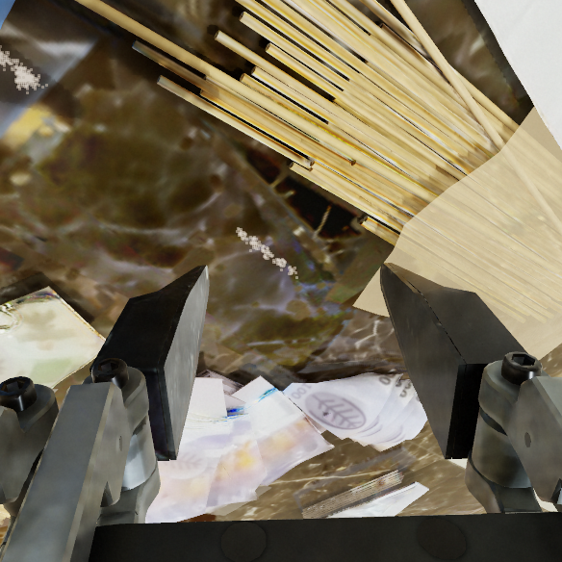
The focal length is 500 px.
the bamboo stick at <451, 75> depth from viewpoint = 0.19 meters
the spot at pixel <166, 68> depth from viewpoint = 0.17 meters
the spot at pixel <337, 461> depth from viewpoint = 0.47 meters
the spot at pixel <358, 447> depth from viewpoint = 0.45 meters
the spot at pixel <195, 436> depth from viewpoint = 0.33 meters
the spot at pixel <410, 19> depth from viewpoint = 0.17 meters
